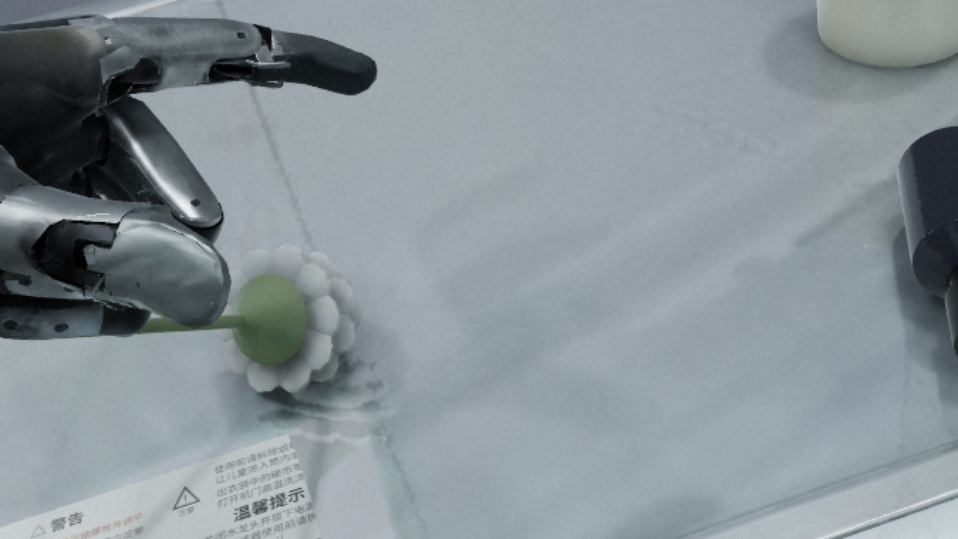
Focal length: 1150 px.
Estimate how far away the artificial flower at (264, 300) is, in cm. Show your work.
Physical span ~ 5.4 cm
Opposite edges: (231, 370), (292, 244)
Apparent span = sqrt((292 - 231)**2 + (370 - 244)**2) = 140 px
Distance from the camera = focal length * physical span / apparent span = 1150 * 5.4 / 140 = 44.4 cm
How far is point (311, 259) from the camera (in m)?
0.43
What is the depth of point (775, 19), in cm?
59.4
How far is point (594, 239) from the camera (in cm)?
48.4
